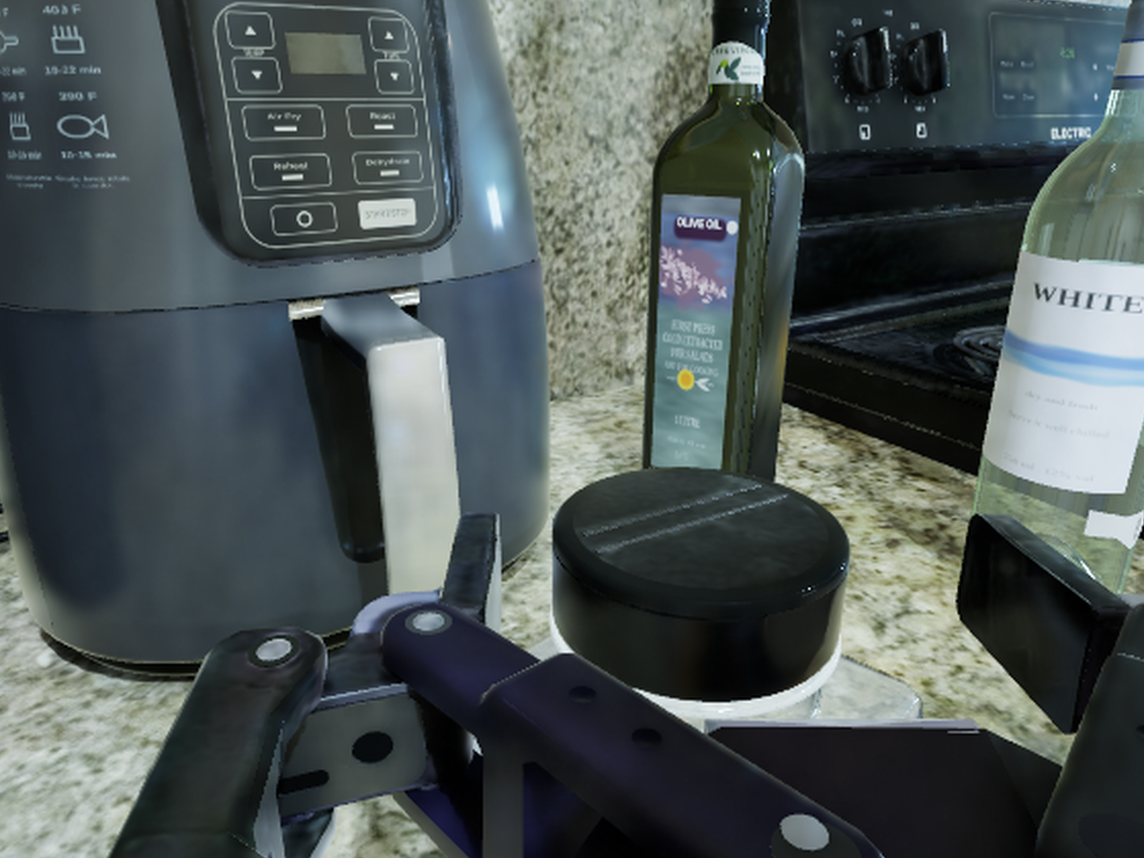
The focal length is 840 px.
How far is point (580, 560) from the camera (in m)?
0.14
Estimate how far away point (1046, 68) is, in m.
0.82
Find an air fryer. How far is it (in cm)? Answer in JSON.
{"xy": [344, 91], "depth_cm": 30.8}
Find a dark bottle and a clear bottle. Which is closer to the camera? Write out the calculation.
Dark bottle: pixel (715, 400), depth: about 50.2 cm
Clear bottle: pixel (1069, 314), depth: about 37.5 cm
Depths: 37.5 < 50.2
Closer: clear bottle
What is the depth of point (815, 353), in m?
0.69
